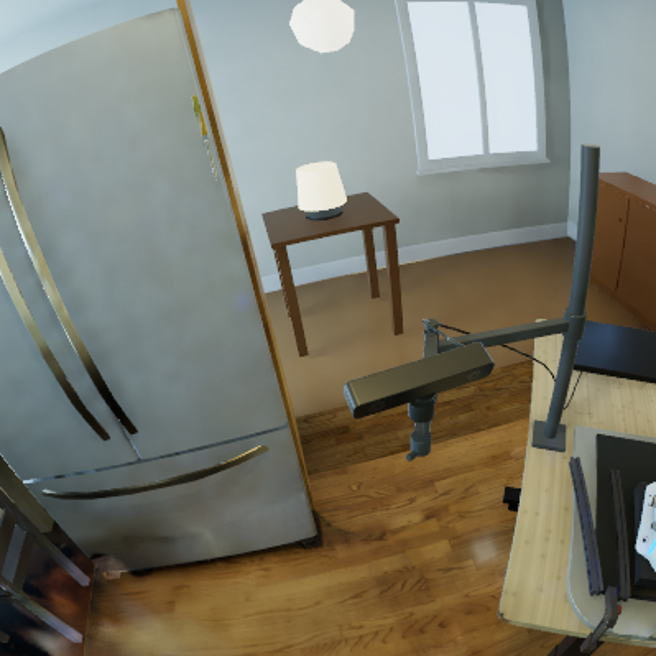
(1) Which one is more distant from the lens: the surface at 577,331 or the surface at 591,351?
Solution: the surface at 591,351
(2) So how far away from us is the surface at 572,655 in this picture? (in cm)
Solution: 71.3 centimetres
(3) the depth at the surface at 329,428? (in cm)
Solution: 223.4 centimetres
